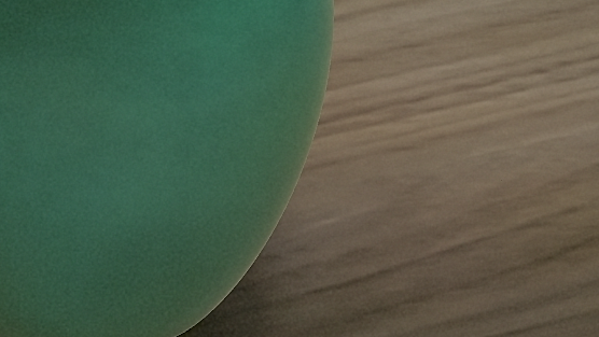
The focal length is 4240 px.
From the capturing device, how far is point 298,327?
1.995 ft

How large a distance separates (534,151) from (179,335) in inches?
3.54

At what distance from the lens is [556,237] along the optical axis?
2.105ft

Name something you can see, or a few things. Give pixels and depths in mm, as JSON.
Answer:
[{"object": "green toy apple", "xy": [25, 130], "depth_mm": 561}]

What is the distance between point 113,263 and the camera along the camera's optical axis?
57.6cm

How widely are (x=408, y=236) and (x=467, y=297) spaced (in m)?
0.02

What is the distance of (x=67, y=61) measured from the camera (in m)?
0.56

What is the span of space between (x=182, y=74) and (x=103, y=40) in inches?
0.48

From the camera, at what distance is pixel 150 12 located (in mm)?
557

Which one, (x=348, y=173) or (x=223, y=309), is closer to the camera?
(x=223, y=309)

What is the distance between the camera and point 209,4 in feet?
1.84

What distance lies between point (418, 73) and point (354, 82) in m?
0.01

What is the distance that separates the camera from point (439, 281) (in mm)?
625

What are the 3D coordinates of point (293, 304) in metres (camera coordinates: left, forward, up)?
(0.001, 0.615, -0.020)

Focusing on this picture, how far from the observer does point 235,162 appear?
0.57 metres

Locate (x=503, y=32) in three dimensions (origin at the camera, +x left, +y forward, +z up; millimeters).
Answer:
(-34, 712, 23)
